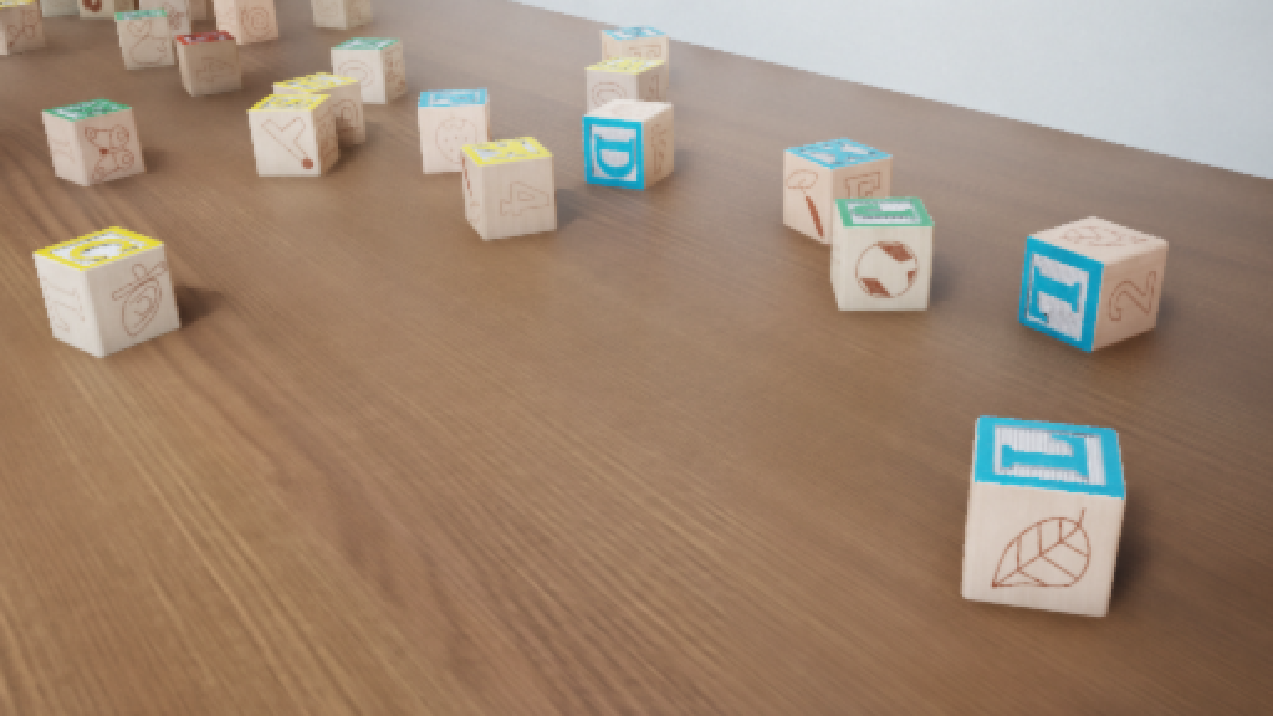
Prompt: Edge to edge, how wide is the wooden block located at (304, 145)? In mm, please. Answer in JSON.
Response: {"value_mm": 37}

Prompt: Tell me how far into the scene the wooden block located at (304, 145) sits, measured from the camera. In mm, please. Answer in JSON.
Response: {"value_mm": 557}

